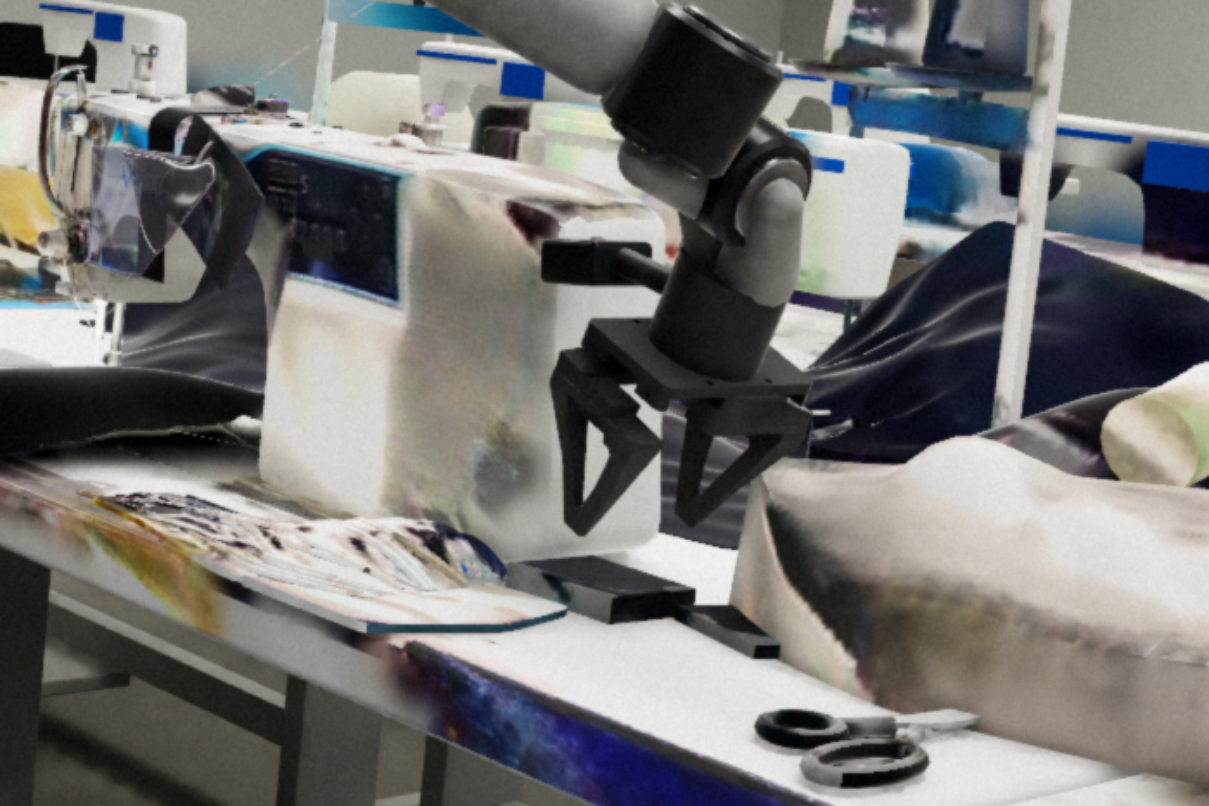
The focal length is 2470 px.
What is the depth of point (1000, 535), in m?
1.12
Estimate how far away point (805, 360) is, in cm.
228.5
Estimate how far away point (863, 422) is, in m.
1.90
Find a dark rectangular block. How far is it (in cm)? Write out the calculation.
Location: (594, 576)
Edges: (514, 562), (674, 613)
Span in the image = √((674 − 514)² + (613 − 562)²) = 168 px
True span ≈ 8.7 cm
Distance = focal length × true span / span in the image = 2470 × 8.7 / 168 = 127.9 cm
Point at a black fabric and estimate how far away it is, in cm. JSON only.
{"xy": [4, 410], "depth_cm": 147.6}
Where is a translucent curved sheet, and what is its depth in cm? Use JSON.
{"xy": [130, 203], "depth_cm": 157.0}
